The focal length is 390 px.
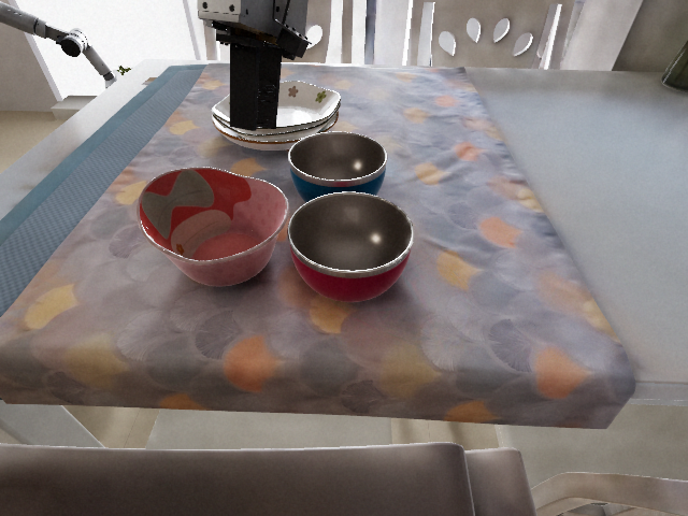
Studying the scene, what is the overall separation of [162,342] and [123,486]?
247 millimetres

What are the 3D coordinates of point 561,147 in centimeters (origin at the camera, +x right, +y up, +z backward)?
(36.3, 18.4, -65.6)

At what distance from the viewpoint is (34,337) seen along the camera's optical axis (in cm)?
35.5

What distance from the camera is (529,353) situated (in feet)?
1.18

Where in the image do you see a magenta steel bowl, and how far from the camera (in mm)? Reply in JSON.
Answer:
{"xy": [375, 247], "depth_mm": 436}

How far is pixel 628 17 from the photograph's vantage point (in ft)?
2.90

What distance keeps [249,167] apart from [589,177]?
0.51 m

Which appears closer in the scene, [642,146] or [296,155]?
[296,155]

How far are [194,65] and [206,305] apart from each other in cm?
75.3

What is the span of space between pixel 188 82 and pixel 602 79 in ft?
3.03

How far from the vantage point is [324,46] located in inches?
39.94

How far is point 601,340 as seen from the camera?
0.37 meters

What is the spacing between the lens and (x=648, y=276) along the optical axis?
0.44 m

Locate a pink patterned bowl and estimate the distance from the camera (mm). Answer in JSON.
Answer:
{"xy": [201, 226], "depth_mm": 453}

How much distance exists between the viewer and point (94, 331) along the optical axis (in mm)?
360

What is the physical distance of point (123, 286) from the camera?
1.342 feet

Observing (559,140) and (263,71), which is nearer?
(263,71)

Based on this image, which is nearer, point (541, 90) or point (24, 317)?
point (24, 317)

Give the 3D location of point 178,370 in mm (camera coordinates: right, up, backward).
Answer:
(-144, -98, -343)
